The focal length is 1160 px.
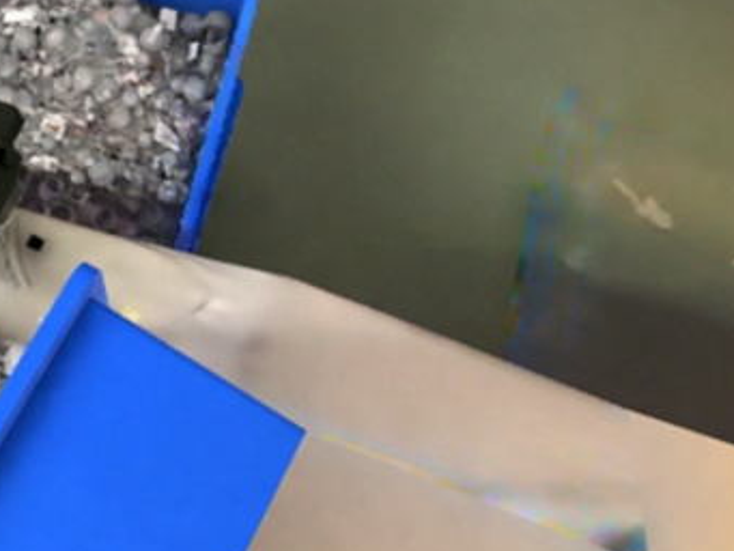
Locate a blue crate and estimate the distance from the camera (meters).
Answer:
(85, 435), 0.790 meters

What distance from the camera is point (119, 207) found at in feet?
4.978

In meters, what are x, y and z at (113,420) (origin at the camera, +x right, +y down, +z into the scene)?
(-0.174, 0.099, 0.796)

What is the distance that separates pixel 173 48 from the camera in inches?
59.31

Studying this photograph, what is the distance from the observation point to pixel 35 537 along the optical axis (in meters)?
0.770

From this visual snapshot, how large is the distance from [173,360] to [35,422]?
3.98 inches

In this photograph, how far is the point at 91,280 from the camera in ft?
2.613

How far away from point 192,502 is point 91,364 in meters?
0.116

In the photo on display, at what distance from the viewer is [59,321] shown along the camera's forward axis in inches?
30.86

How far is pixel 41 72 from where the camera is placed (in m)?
1.437

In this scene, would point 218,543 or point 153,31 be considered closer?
point 218,543

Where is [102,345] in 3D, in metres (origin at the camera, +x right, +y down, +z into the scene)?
(-0.184, 0.048, 0.805)

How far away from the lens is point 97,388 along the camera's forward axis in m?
0.798

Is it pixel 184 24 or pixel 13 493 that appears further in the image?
pixel 184 24

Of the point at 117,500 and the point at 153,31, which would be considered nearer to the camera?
the point at 117,500

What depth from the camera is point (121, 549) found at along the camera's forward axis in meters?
0.781

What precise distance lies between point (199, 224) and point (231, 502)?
0.923 m

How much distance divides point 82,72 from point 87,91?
0.044m
